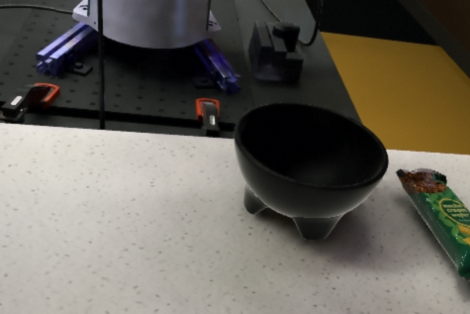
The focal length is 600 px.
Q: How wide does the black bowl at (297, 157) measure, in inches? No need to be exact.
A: 4 in
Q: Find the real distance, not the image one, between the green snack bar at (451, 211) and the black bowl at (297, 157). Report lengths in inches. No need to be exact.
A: 5 in
